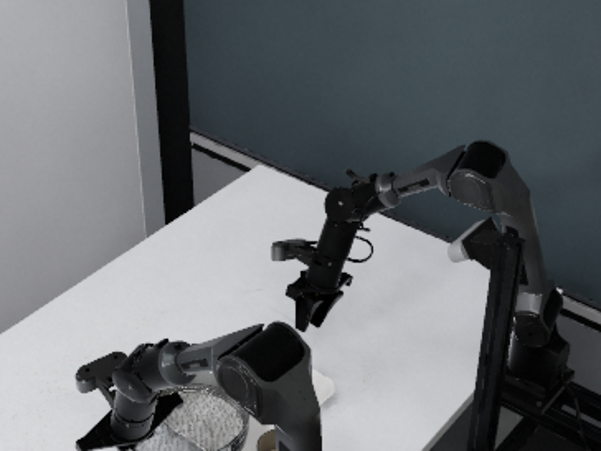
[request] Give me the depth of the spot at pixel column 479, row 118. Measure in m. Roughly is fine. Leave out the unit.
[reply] 2.2
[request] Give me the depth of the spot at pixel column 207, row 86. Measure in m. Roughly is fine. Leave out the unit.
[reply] 2.7
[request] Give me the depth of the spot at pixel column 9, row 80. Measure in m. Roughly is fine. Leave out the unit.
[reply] 2.4
